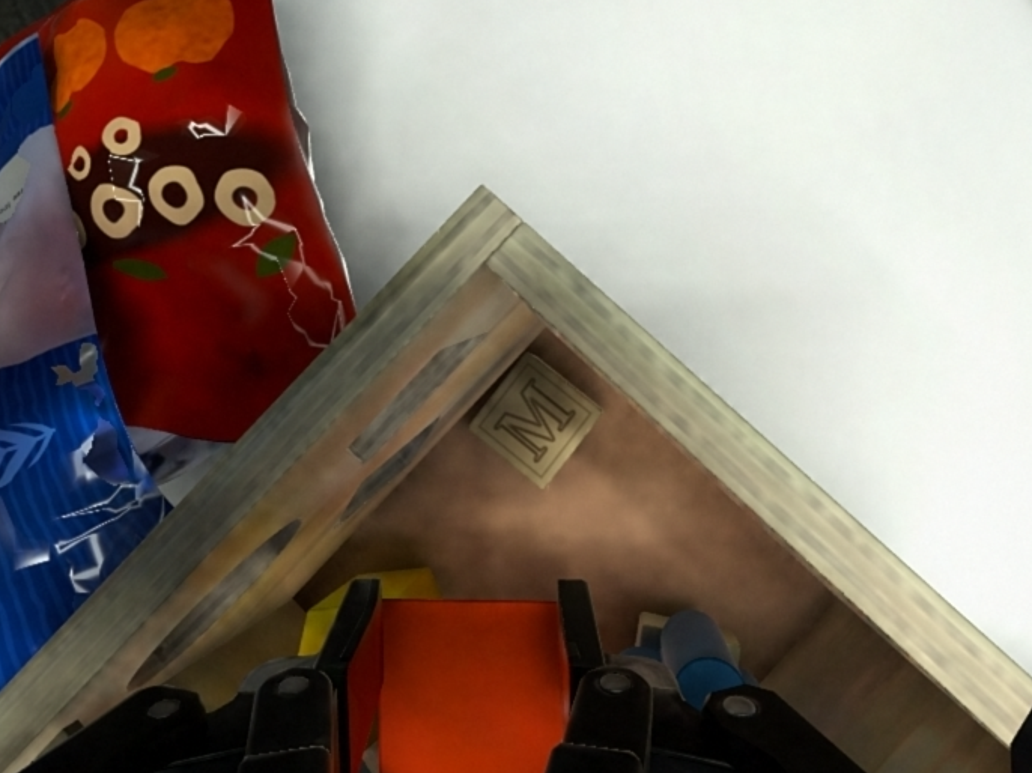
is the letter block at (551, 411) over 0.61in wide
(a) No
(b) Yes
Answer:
(b)
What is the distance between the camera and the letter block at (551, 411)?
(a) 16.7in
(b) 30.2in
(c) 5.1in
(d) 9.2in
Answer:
(d)
